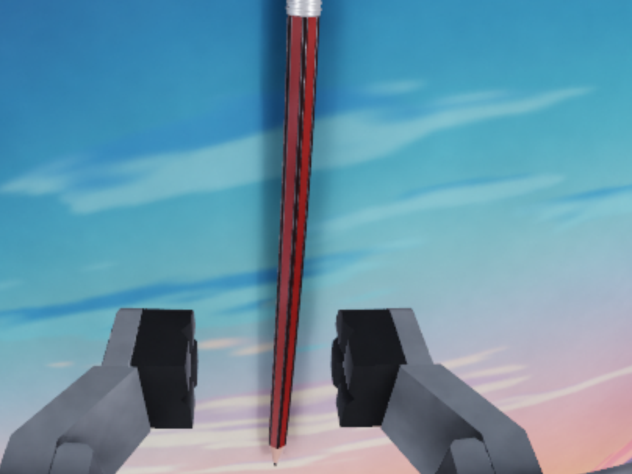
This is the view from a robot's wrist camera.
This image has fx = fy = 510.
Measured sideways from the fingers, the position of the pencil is 0.3 inches to the right.
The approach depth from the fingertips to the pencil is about 1.2 inches.
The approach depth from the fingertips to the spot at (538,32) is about 1.4 inches.
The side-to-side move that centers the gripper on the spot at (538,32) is 2.6 inches to the right.
